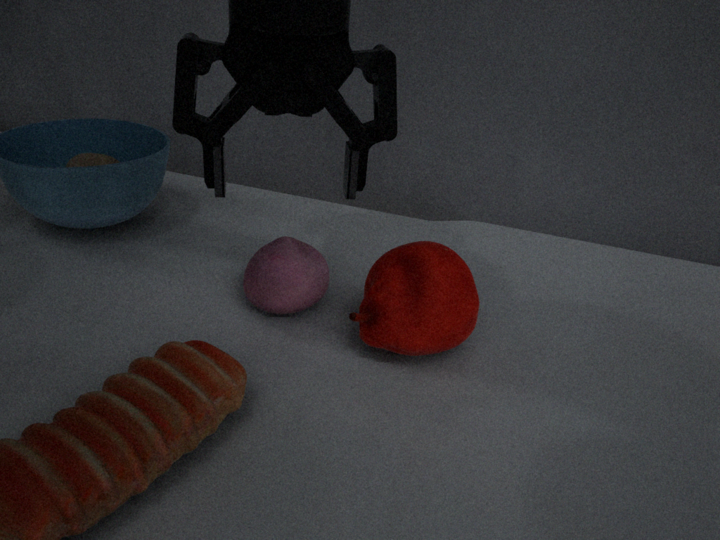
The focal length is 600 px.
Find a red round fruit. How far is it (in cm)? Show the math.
Location: (410, 300)
Edges: (364, 284), (477, 314)
Apparent size = √((477 - 364)² + (314 - 284)²) = 117 px
Physical size ≈ 8.2 cm
Distance from the camera = focal length × physical size / apparent size = 600 × 8.2 / 117 = 42.1 cm
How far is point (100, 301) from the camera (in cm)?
45.3
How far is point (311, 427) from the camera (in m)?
0.354
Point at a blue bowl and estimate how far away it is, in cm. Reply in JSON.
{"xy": [122, 193], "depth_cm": 51.7}
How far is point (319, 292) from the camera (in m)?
0.455
